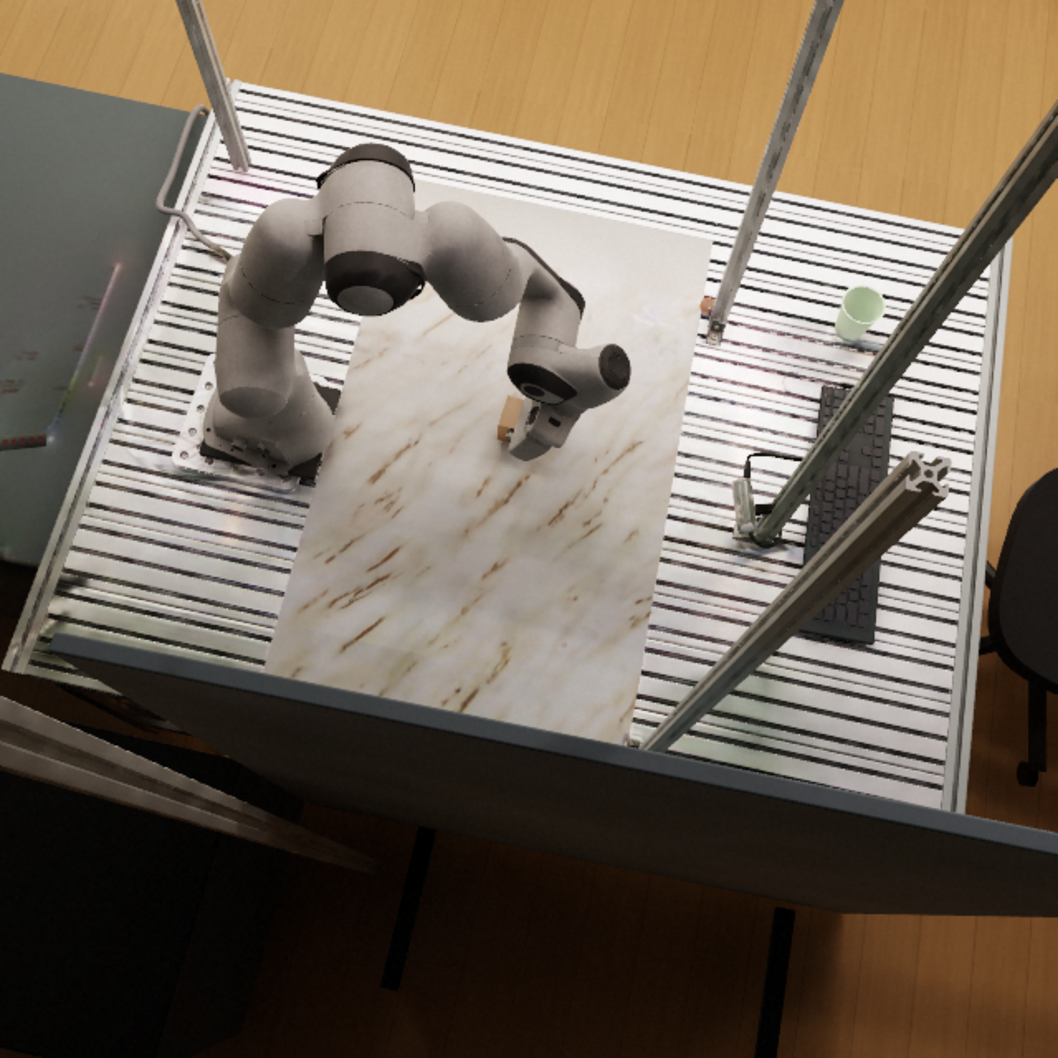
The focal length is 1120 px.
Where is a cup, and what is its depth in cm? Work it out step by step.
Pixel: (857, 305)
Opposite edges: (836, 332), (877, 291)
Size in pixels = sqrt((877 - 836)**2 + (332 - 291)**2) = 58 px
True size ~ 10.1 cm
Distance = focal length * true size / size in pixels = 1120 * 10.1 / 58 = 195.0 cm
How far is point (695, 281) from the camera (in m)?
2.084
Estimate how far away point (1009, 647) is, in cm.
215.9
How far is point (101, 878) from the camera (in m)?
1.765
